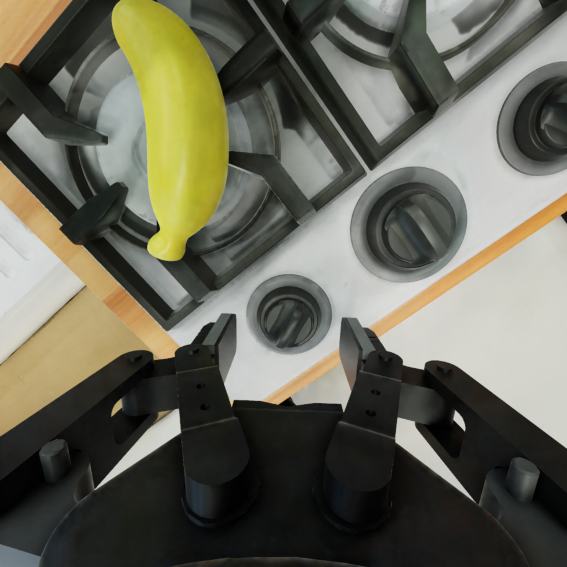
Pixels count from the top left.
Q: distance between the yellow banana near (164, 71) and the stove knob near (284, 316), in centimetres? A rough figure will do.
11 cm.

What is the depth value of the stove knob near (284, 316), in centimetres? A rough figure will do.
16 cm.

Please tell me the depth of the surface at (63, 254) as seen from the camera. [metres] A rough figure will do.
0.18 m.

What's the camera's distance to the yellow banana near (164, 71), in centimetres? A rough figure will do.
10 cm.

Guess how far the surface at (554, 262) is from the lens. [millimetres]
741 mm.

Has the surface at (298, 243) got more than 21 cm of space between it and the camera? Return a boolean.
False

